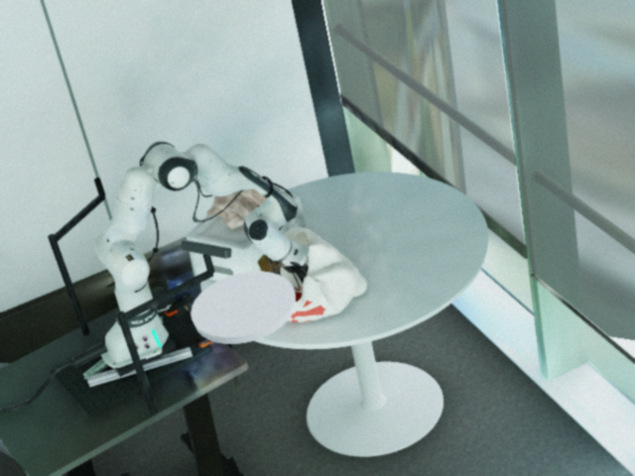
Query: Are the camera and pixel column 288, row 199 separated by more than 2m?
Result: yes
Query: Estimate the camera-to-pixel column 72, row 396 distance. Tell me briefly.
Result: Seen from the camera, pixel column 72, row 396 lies at a depth of 4.39m.
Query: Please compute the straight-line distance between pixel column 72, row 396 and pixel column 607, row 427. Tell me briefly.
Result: Measured in 3D, the distance from pixel column 72, row 396 to pixel column 607, row 427 is 1.88m.
